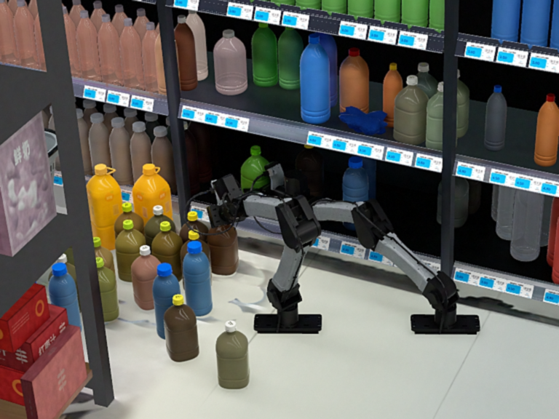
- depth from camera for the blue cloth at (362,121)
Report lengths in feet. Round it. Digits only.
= 12
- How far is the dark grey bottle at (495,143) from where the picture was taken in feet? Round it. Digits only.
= 12
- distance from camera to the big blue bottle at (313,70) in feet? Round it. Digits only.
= 12
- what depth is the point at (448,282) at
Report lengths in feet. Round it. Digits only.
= 12
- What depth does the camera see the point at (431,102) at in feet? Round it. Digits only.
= 12
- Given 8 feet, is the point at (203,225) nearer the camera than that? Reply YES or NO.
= NO
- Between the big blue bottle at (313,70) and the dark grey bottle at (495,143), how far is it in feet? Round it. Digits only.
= 2
